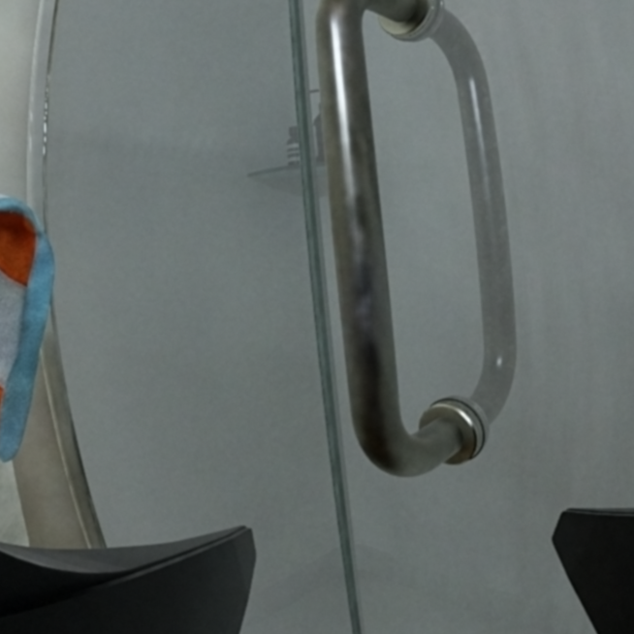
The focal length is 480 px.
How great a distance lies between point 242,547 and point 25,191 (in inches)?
35.67

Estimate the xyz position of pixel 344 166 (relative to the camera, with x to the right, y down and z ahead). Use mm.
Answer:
(9, -51, 156)

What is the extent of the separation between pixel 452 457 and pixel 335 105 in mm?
162

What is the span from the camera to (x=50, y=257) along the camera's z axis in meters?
0.390

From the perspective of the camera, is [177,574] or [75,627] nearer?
[75,627]

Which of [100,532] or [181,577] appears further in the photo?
[100,532]

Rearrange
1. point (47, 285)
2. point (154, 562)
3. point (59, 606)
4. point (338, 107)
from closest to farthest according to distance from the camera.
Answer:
point (59, 606) → point (154, 562) → point (338, 107) → point (47, 285)

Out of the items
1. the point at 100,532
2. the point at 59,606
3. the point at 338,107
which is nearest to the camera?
the point at 59,606

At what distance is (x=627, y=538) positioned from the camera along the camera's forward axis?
72 millimetres

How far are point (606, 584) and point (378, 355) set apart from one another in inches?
4.16

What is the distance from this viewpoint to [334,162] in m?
0.157

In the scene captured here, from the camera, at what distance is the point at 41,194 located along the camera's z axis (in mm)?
775

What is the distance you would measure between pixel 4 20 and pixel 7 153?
278 millimetres

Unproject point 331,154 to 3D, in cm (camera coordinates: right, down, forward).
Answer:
(0.5, -5.6, 15.8)

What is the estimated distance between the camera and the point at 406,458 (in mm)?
177

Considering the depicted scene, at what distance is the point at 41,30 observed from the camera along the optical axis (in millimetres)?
714

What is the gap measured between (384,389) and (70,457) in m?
0.886

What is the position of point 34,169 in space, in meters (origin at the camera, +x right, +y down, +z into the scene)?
(-0.538, -0.248, 0.759)

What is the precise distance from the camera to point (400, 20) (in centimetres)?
18.5

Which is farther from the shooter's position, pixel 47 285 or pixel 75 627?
pixel 47 285

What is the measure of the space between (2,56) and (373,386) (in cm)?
96.6

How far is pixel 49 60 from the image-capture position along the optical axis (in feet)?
2.401

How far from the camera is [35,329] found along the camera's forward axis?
0.367 metres
